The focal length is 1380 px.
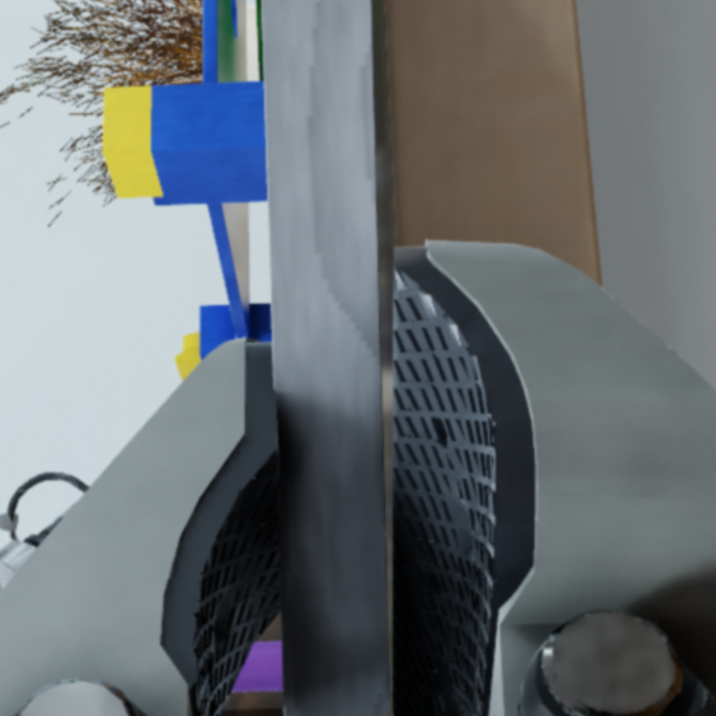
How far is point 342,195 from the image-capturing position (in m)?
0.114

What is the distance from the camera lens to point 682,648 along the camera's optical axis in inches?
3.52

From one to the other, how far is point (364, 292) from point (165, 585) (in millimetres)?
30

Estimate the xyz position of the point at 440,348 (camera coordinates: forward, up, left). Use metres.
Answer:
(0.095, 0.001, -0.006)

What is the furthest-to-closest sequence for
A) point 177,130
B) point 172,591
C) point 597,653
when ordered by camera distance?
point 177,130, point 172,591, point 597,653

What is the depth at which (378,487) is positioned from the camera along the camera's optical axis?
0.114 meters

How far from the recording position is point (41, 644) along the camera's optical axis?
0.316ft

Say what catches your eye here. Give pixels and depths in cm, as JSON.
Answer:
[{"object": "dried brown sprigs", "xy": [172, 50], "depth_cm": 109.2}, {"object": "panel", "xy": [340, 138], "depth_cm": 11.4}]

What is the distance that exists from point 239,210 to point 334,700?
44.1 centimetres

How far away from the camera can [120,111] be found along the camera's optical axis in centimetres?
42.3

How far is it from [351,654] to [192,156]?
323 millimetres

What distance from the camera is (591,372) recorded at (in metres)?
0.089

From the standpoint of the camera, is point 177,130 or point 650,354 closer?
point 650,354

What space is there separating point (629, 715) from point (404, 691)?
58 millimetres

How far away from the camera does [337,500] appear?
0.114 meters

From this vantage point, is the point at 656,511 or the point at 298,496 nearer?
the point at 656,511

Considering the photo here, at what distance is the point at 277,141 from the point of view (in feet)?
0.374

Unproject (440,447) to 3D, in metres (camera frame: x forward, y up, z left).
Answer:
(0.102, -0.007, -0.006)
